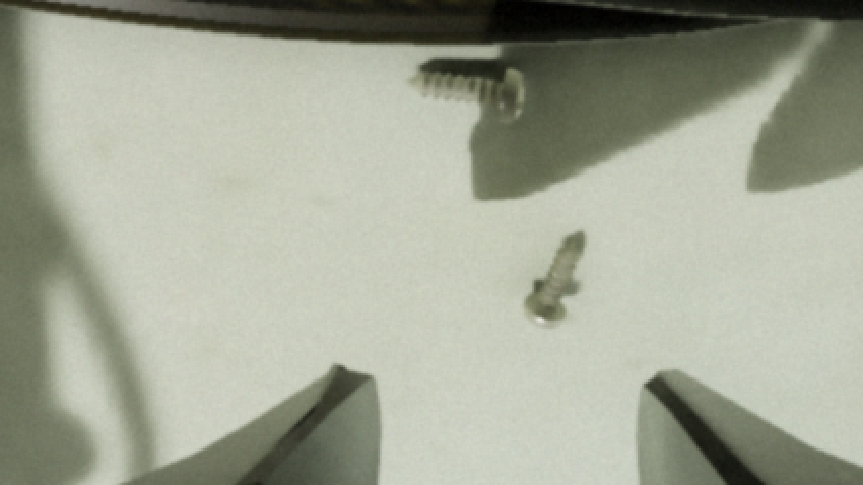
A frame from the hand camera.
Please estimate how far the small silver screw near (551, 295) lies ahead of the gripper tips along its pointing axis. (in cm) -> Something like 2.8 centimeters.
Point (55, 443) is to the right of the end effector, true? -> no
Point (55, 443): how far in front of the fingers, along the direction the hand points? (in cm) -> About 3.0 centimeters along the axis.
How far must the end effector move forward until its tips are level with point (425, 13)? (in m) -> 0.023 meters or so.
